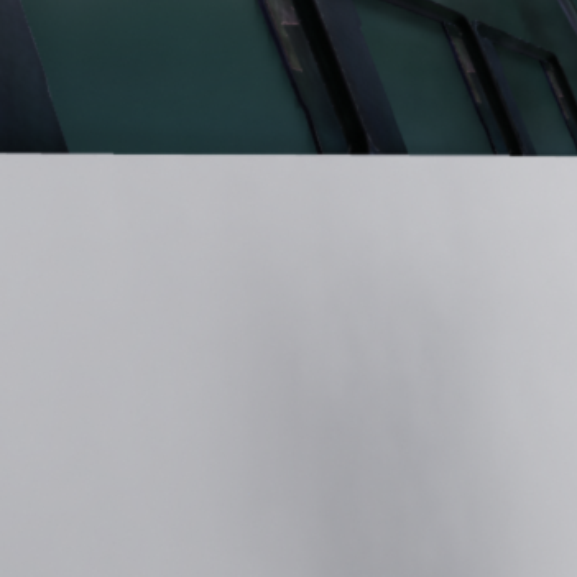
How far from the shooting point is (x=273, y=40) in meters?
0.275

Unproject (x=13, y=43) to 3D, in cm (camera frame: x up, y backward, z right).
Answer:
(4.7, -18.4, -5.3)

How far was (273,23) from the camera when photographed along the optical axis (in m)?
0.275

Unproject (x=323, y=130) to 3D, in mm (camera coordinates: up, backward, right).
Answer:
(47, -277, 10)

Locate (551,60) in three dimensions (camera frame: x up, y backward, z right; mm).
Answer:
(147, -577, 169)

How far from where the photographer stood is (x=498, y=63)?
0.476 metres

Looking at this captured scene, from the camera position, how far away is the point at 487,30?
46.6 cm

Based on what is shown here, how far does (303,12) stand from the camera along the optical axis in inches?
11.48

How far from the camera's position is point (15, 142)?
0.176 metres

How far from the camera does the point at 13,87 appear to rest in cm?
18.0

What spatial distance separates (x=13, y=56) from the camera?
0.183 metres

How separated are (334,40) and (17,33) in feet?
0.473

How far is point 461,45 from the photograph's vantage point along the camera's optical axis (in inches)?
16.80
